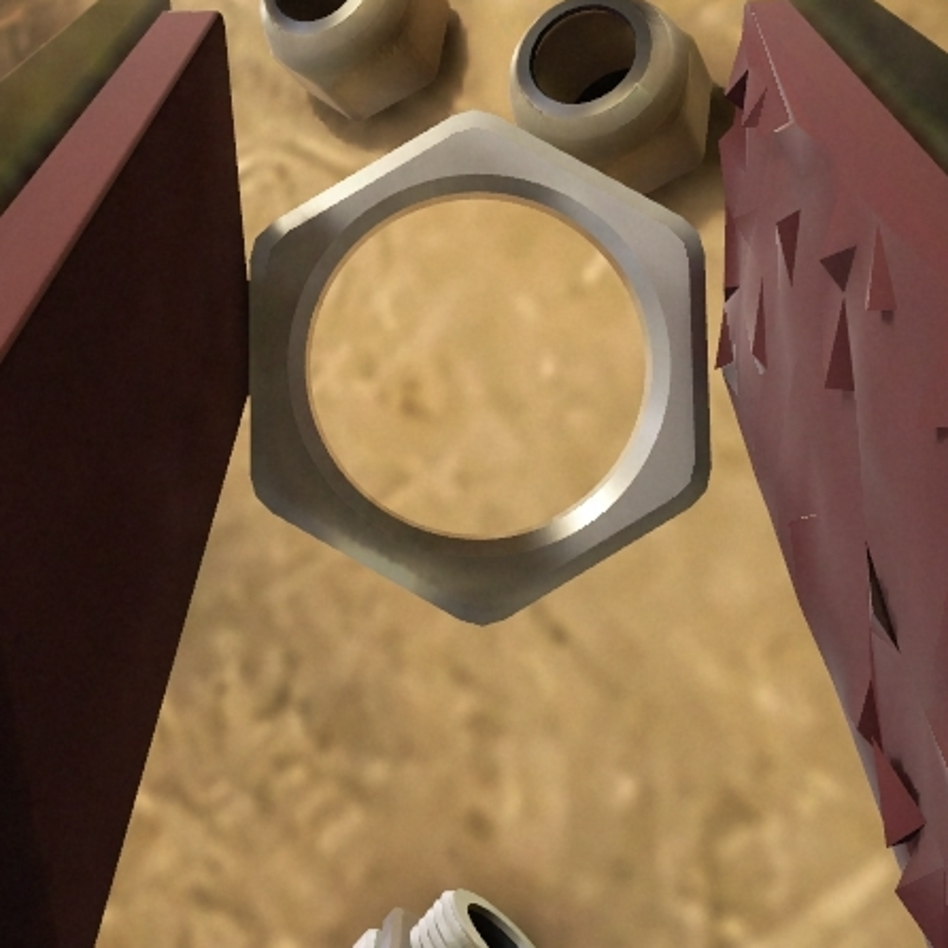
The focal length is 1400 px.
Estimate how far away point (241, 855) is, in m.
0.216
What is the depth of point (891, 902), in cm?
17.9
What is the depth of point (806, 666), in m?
0.193
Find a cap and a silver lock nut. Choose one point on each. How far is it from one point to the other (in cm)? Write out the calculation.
Cap: at (647, 105), depth ≈ 21.0 cm
Silver lock nut: at (313, 258), depth ≈ 7.8 cm
Difference in the image plane ≈ 4.6 cm
Depth difference = 21.0 − 7.8 = 13.2 cm
Distance = √(difference in the image plane² + depth difference²) = √(4.6² + 13.2²) = 14.0 cm
